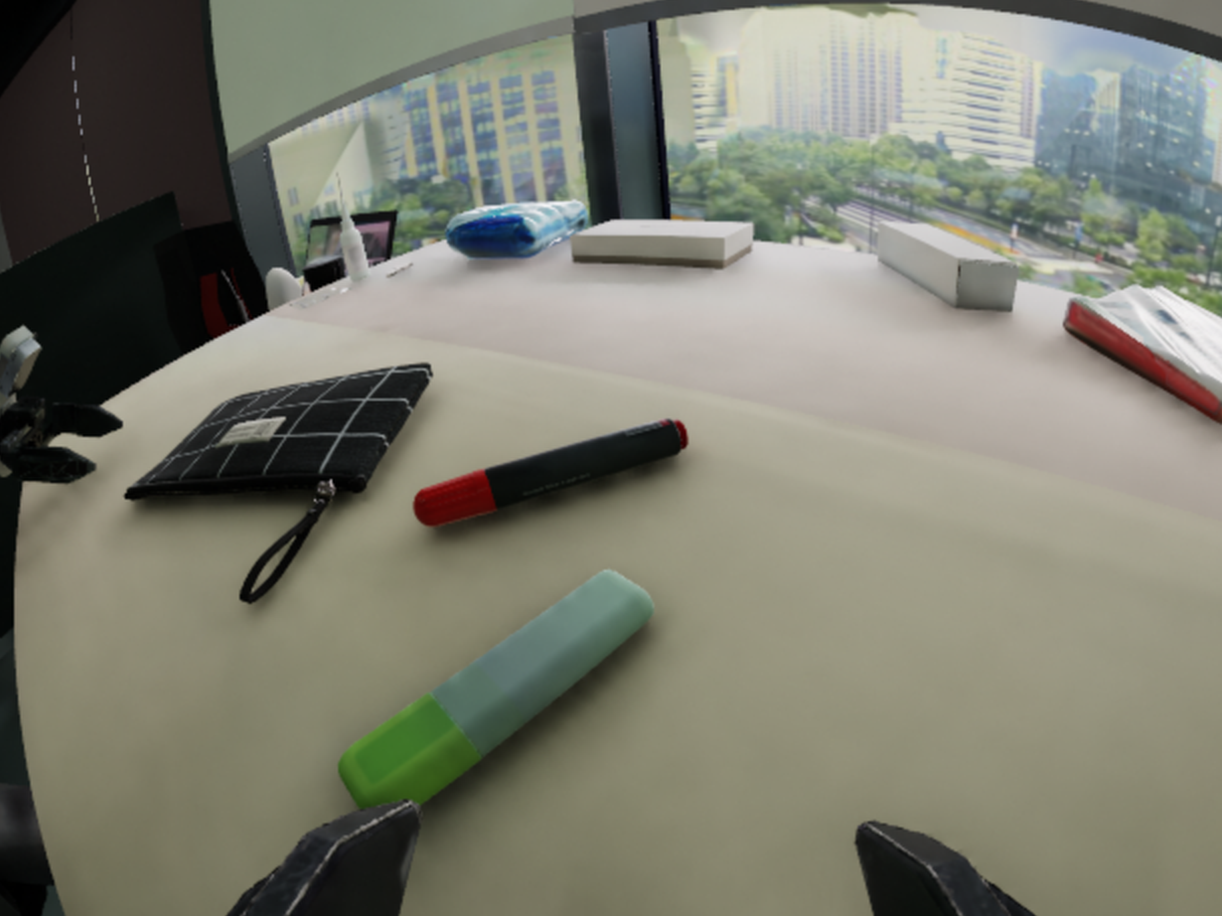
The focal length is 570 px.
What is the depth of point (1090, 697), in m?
0.136
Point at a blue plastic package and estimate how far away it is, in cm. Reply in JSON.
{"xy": [472, 234], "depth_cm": 65.8}
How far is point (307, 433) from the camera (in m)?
0.280
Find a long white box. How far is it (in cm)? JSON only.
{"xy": [912, 244], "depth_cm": 48.5}
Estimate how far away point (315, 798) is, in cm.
12.6
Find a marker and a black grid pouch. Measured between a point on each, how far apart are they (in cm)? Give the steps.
Marker: pixel (514, 480), depth ≈ 23.4 cm
Black grid pouch: pixel (335, 453), depth ≈ 26.7 cm
Gap in the image plane ≈ 11.3 cm
Depth gap = 26.7 − 23.4 = 3.3 cm
Total distance = √(gap in the image plane² + depth gap²) = √(11.3² + 3.3²) = 11.8 cm
